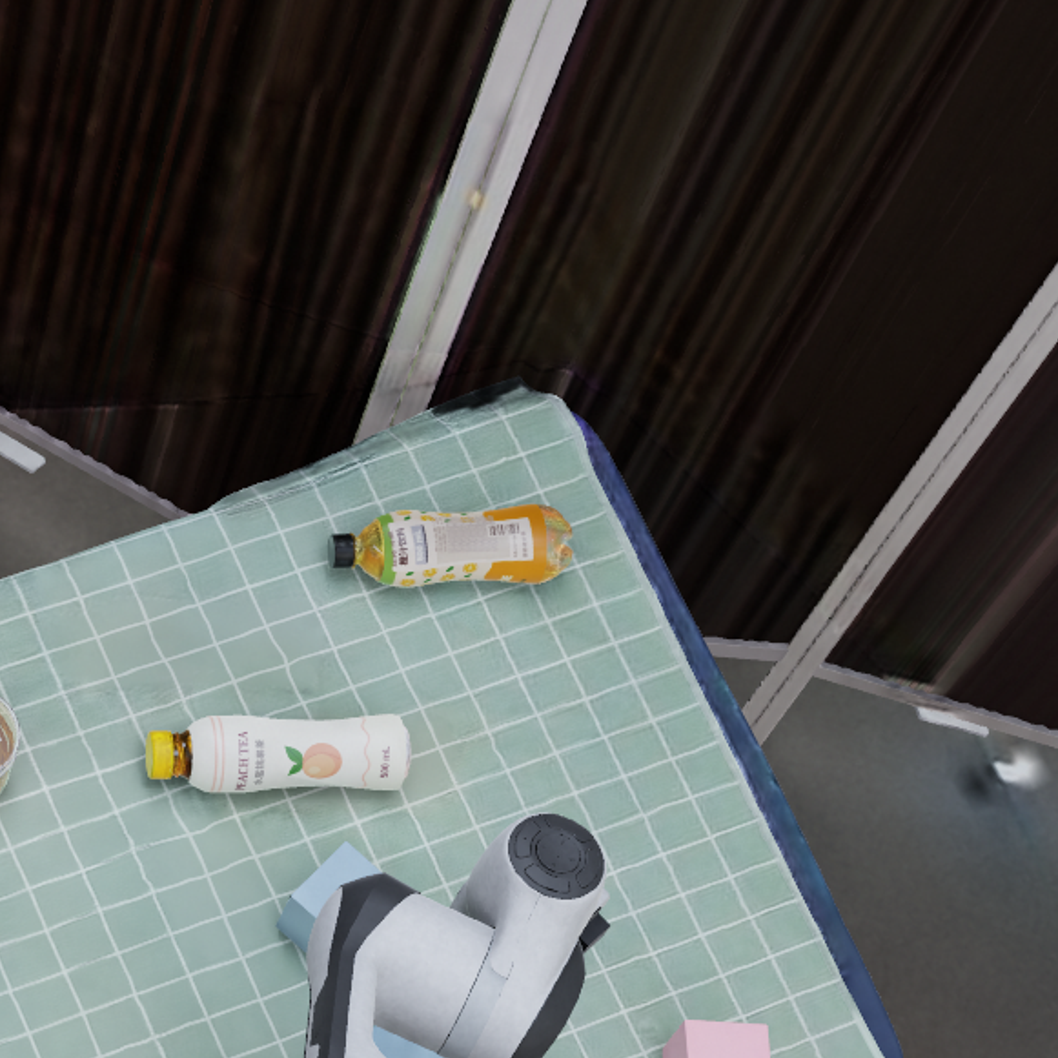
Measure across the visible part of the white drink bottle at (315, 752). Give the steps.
Real size ≈ 19.7 cm
Edge pixels: (175, 754), (411, 752)
Apparent size = √((411 − 175)² + (754 − 752)²) = 236 px
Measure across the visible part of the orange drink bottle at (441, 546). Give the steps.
Real size ≈ 18.1 cm
Edge pixels: (355, 549), (564, 543)
Apparent size = √((564 − 355)² + (549 − 543)²) = 209 px
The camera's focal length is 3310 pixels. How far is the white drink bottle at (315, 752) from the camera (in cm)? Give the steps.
Depth = focal length × real size / apparent size = 3310 × 19.7 / 236 = 276.3 cm
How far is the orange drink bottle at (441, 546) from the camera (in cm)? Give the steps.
Depth = focal length × real size / apparent size = 3310 × 18.1 / 209 = 286.7 cm
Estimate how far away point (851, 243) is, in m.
2.830
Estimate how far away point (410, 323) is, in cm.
298.7
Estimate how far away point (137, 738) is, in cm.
279.0
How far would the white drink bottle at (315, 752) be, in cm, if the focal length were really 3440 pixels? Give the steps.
Depth = focal length × real size / apparent size = 3440 × 19.7 / 236 = 287.2 cm
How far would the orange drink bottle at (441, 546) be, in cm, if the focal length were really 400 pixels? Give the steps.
Depth = focal length × real size / apparent size = 400 × 18.1 / 209 = 34.6 cm
